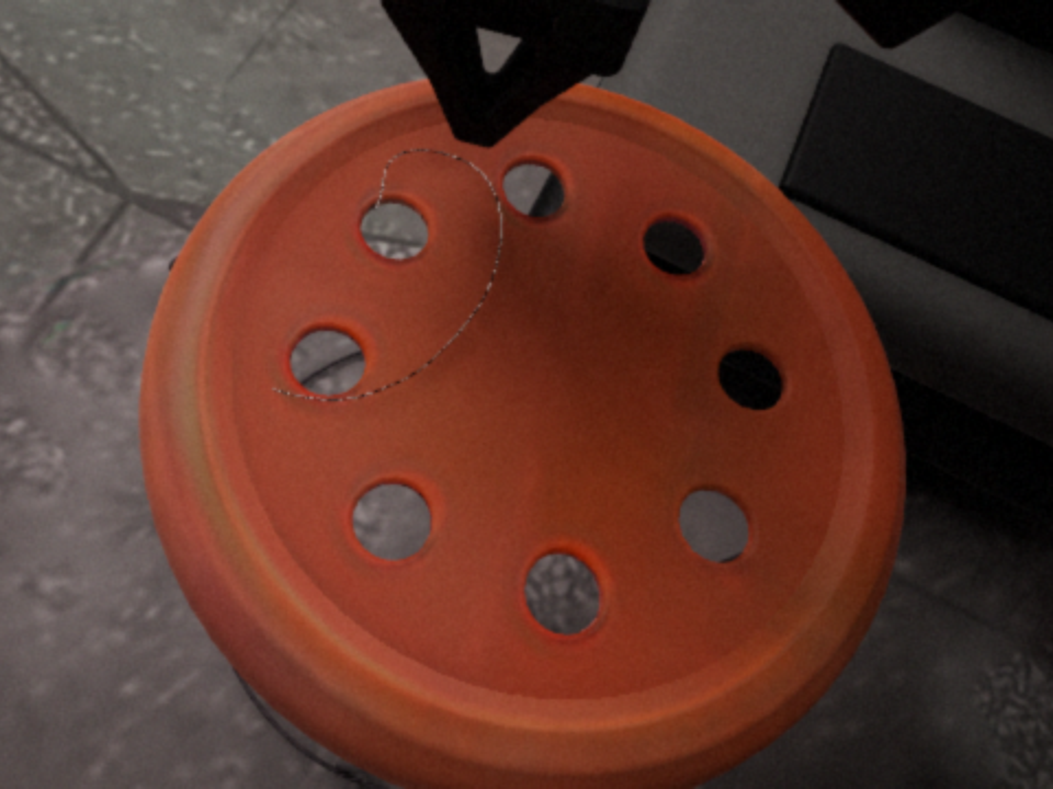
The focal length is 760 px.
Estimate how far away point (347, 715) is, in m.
0.224
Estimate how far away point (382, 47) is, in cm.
75.2
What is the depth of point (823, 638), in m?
0.246
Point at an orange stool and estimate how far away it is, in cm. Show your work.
Position in the image: (270, 494)
Edges: (138, 433), (903, 433)
Span in pixels = 903 - 138 = 765 px
Actual span ≈ 27.0 cm
Distance = focal length * actual span / span in pixels = 760 * 27.0 / 765 = 26.8 cm
